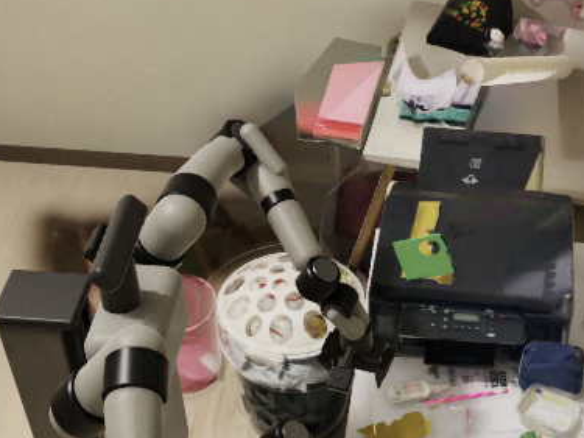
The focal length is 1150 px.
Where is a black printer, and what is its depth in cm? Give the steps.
Position in the image: (491, 240)
Opposite edges: (377, 241), (573, 257)
Span in the image = √((573 - 377)² + (257 - 241)²) = 197 px
Real span ≈ 39.5 cm
Depth = focal length · real span / span in the image = 1150 · 39.5 / 197 = 230.6 cm
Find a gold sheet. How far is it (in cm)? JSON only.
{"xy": [404, 429], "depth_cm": 222.3}
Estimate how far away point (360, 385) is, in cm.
230.3
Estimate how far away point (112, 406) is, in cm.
154.3
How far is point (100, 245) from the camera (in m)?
1.651
